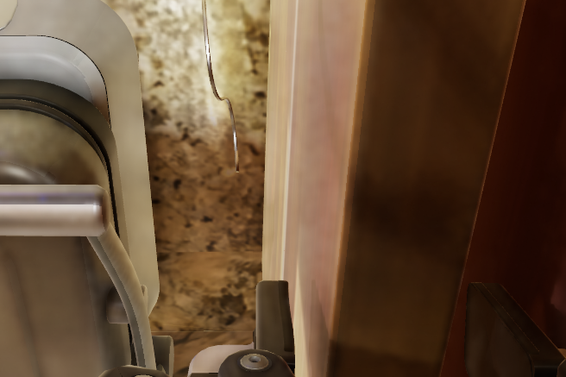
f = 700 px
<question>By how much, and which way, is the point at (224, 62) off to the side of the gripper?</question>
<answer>Just about 4.7 cm left.</answer>
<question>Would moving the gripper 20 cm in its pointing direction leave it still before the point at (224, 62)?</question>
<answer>Yes.</answer>
